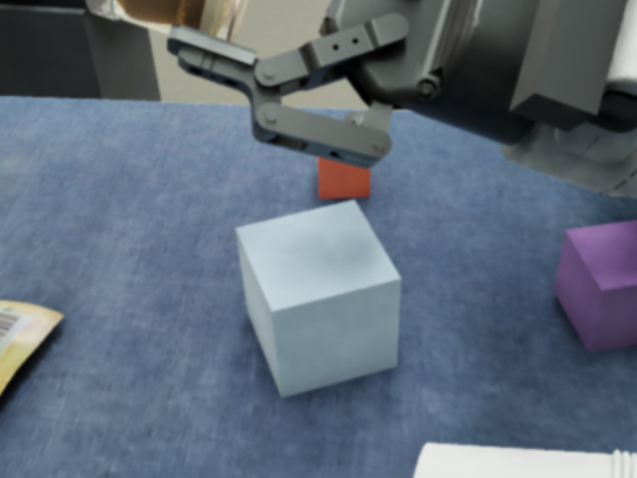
Quick one: depth of the purple cube seen at (x=632, y=265)?
Options: 47.3 centimeters | 27.8 centimeters
47.3 centimeters
Range to the surface at (x=101, y=82)?
Options: 89.9 centimeters | 156.5 centimeters | 51.7 centimeters | 29.7 centimeters
89.9 centimeters
the depth at the surface at (x=550, y=464)?
Options: 36.9 centimeters | 16.8 centimeters
36.9 centimeters
Distance from camera to the blue box seen at (x=329, y=291): does it exceed 70 centimeters?
Options: No | Yes
No
What's the depth of the surface at (x=271, y=294) in this frame?
Options: 44.0 centimeters | 166.6 centimeters | 85.6 centimeters
44.0 centimeters
What's the z-distance of the surface at (x=33, y=365) from the camera?
Options: 12.9 centimeters | 20.3 centimeters | 50.2 centimeters | 31.9 centimeters
50.2 centimeters
Find the real distance, not the image one, between the purple cube seen at (x=632, y=265) and the blue box seen at (x=329, y=291).
Options: 4.5 centimeters | 2.3 centimeters | 16.8 centimeters | 8.7 centimeters
16.8 centimeters
